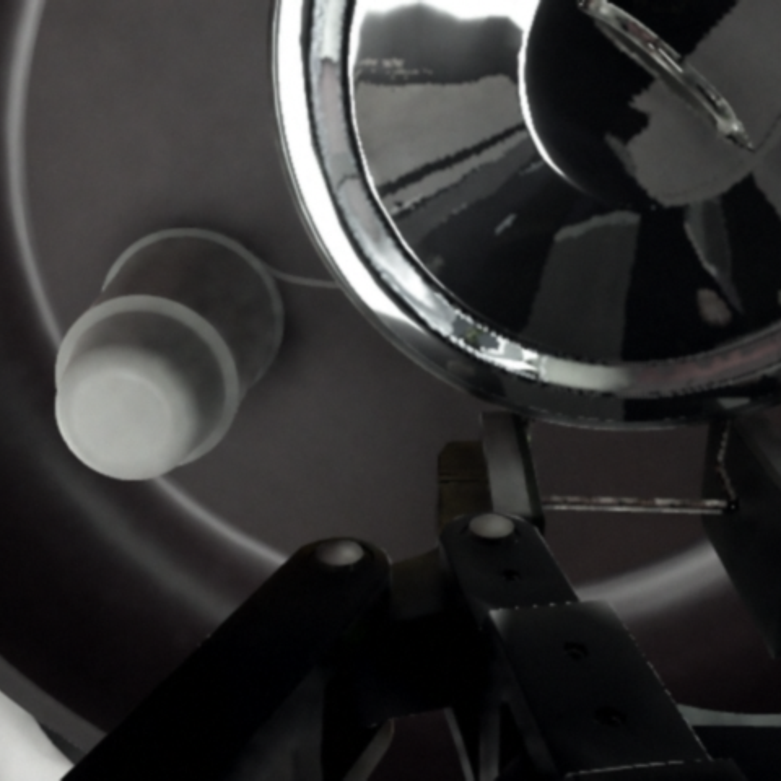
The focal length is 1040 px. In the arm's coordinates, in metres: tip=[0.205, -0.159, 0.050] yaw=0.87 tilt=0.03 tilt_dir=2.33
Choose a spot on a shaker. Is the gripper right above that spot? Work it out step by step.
Shaker: pixel (181, 363)
Spot straight below the gripper: (536, 305)
Gap right in the picture ~ -0.076 m
Gap up in the picture ~ 0.008 m (measured in the arm's xy plane; from this camera angle, the point appears below the landing spot)
Picture right, in the arm's axes = (cos(yaw), sin(yaw)) = (cos(0.87), sin(0.87)) = (0.645, 0.764)
Picture up, in the arm's axes = (-sin(yaw), cos(yaw)) = (-0.764, 0.645)
Move = gap right * picture right + gap up * picture up = -0.076 * (0.645, 0.764) + 0.008 * (-0.764, 0.645) = (-0.055, -0.053) m
Target = tip + move = (0.205, -0.159) + (-0.055, -0.053) = (0.150, -0.212) m
Length of the move = sqrt((-0.055)**2 + (-0.053)**2) = 0.076 m
Lined up (within 0.02 m)? 0.076 >= 0.02, so no
